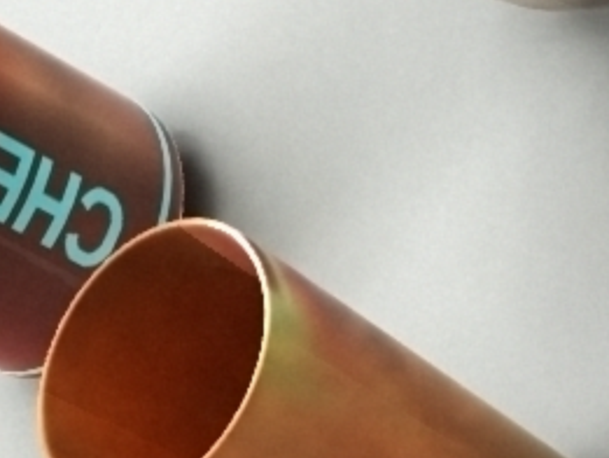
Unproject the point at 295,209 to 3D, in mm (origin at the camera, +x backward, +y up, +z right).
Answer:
(-1033, 4, -2)

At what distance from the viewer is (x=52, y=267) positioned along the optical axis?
1023 millimetres

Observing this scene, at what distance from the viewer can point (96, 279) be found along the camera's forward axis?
0.89 meters

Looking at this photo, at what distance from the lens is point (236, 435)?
0.85 metres

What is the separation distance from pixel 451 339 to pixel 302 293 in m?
0.12

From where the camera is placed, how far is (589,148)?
978mm

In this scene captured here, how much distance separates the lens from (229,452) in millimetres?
847

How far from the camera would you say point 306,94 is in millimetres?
1045

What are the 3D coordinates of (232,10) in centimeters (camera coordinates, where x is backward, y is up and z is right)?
(-107.3, 4.8, -1.6)

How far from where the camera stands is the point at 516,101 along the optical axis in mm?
998

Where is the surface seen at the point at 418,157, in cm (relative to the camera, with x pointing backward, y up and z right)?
(-101.2, 1.5, 2.4)

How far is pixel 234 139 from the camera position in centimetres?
105.5

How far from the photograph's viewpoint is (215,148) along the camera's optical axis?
1.06 metres
